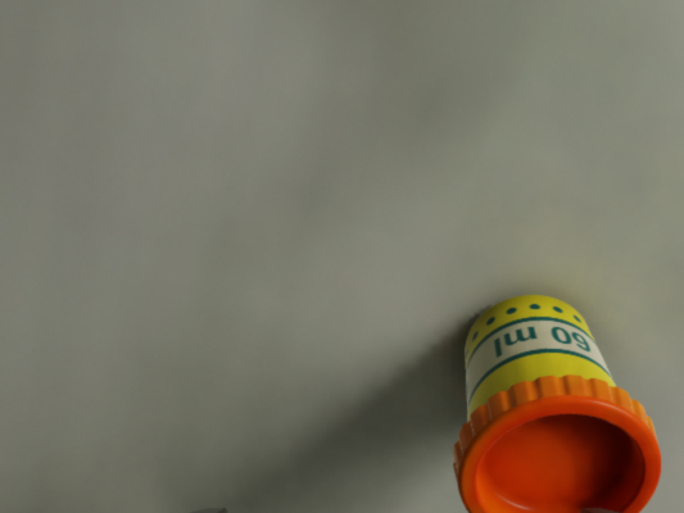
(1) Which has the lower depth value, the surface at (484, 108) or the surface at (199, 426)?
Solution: surface at (484, 108)
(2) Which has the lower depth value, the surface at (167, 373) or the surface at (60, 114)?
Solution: surface at (60, 114)
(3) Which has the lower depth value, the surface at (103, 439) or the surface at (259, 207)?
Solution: surface at (259, 207)
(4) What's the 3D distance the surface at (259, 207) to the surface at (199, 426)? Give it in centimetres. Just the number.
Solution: 8.1
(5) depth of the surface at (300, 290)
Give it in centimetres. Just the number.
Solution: 25.1
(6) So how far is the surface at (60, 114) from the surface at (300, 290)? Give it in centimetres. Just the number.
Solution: 7.9
